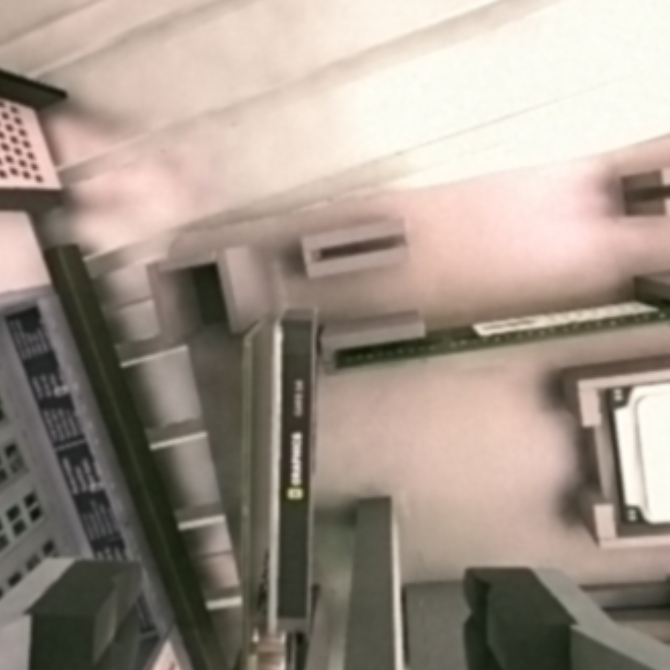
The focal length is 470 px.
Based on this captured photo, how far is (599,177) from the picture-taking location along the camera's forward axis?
0.164 m

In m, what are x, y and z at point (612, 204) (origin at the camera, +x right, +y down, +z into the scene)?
(0.096, -0.048, 0.166)

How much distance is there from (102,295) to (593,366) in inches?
7.75

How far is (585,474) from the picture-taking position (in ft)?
0.628

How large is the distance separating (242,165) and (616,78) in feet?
0.451

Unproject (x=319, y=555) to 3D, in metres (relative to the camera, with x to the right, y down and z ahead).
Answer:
(-0.008, 0.089, 0.212)

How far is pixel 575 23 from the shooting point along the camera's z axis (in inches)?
6.13

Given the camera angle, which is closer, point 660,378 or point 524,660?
point 524,660

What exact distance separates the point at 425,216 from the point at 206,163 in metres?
0.089

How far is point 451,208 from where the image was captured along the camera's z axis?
17.1cm

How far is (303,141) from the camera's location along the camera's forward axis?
174mm

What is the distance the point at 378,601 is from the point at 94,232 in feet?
0.566

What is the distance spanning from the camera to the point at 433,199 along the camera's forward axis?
171 millimetres

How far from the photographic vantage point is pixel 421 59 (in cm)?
16.3

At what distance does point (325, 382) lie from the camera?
0.193 m
